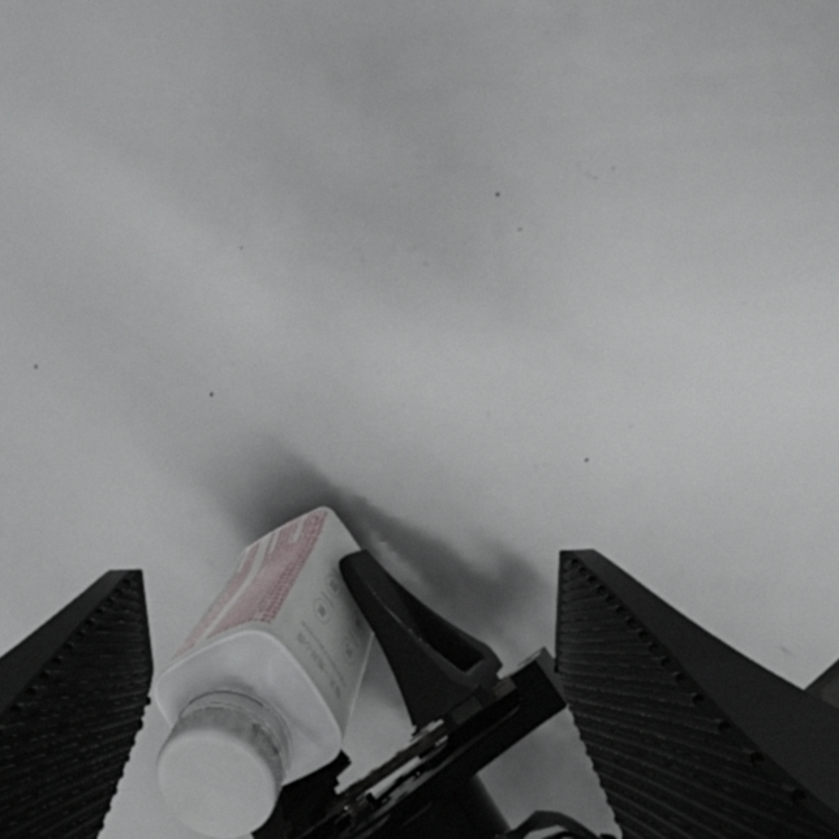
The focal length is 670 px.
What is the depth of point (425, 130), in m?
0.277
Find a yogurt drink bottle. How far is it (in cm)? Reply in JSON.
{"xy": [302, 610], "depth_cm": 24.7}
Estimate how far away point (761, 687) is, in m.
0.071
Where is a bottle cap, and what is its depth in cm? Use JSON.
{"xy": [219, 792], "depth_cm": 20.5}
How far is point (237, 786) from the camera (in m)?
0.204
